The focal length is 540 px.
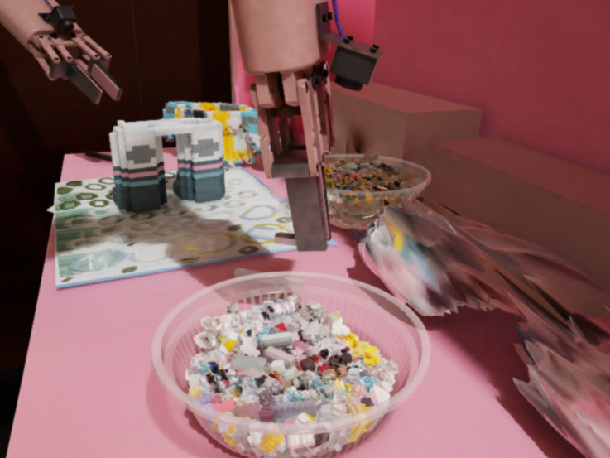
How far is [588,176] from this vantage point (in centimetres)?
51.3

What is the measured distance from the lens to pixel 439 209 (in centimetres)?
51.0

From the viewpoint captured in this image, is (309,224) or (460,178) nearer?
(309,224)

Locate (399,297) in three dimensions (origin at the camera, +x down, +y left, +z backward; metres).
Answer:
(0.053, -0.073, -0.412)

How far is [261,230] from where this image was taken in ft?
1.896

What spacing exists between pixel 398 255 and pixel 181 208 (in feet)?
1.051

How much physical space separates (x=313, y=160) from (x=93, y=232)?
350mm

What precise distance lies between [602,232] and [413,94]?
0.433 meters

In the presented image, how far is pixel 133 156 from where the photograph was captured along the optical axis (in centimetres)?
60.3

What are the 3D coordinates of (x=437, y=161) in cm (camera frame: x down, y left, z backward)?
(-8.0, -15.6, -63.0)

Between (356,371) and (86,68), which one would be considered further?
(86,68)

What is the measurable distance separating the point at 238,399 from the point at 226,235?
29.0 centimetres

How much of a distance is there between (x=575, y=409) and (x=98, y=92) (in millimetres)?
655

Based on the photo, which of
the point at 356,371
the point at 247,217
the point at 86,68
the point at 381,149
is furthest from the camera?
the point at 86,68

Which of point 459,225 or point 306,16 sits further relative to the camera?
point 459,225

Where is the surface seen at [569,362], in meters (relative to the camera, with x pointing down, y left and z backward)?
(0.075, -0.148, -0.300)

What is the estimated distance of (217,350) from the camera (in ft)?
1.097

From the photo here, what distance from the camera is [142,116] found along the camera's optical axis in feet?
3.931

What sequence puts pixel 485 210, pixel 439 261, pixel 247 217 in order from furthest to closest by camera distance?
pixel 247 217 > pixel 485 210 > pixel 439 261

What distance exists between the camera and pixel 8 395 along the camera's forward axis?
905 mm

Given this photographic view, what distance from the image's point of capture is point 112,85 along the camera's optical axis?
28.85 inches

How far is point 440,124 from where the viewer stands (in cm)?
66.6

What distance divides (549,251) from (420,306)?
136 mm
